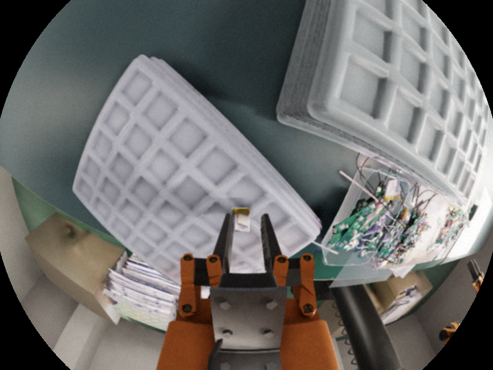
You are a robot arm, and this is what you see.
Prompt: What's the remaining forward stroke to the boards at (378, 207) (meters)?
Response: 0.029

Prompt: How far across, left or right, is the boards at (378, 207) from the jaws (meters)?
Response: right: 0.199

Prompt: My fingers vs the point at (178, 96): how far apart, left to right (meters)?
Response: left: 0.072

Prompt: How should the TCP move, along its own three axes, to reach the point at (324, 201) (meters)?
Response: right: 0.122; down: 0.014; forward: 0.073

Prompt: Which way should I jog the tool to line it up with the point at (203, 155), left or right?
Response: left

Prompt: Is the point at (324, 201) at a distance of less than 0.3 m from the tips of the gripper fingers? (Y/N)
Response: Y

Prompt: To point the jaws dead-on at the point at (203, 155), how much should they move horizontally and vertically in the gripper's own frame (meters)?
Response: left: 0.047; up: 0.067

